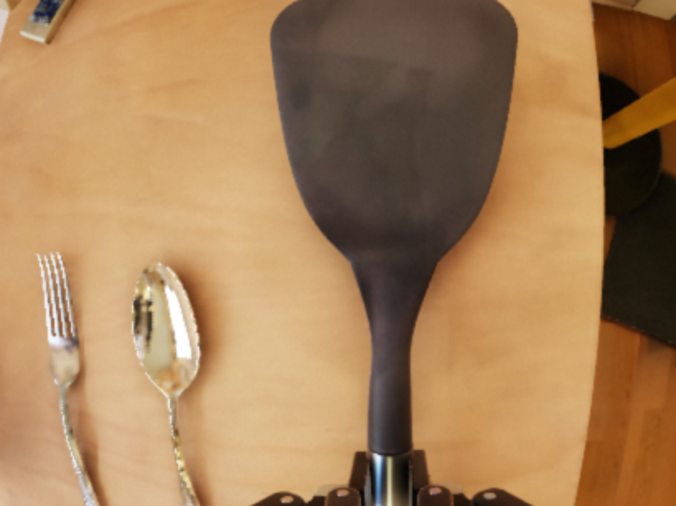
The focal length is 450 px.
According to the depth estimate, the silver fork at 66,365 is 22.9 cm from the camera.
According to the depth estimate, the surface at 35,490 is 24.0 cm from the camera.
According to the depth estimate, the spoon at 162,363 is 22.0 cm from the camera.
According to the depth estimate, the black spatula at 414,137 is 16.7 cm from the camera.
